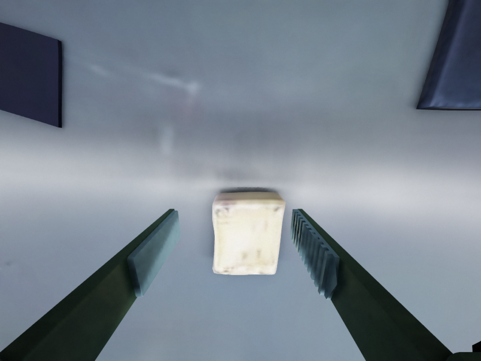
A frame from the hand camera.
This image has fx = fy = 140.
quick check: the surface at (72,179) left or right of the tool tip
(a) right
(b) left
(b)
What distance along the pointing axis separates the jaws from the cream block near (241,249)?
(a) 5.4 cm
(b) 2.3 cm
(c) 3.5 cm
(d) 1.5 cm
(c)
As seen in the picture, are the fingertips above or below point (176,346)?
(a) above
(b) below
(a)
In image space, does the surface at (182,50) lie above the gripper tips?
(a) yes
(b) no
(a)
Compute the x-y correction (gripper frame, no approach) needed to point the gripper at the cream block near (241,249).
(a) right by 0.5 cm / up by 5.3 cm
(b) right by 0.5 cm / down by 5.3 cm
(b)
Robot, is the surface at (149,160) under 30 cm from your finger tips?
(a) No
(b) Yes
(b)
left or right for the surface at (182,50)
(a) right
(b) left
(b)
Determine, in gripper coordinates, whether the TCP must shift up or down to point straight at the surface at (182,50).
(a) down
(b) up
(b)
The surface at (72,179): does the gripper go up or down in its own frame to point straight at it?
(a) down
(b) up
(b)
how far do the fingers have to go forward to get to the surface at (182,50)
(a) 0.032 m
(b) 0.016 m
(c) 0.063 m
(c)
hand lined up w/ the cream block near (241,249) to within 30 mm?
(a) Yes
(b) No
(b)
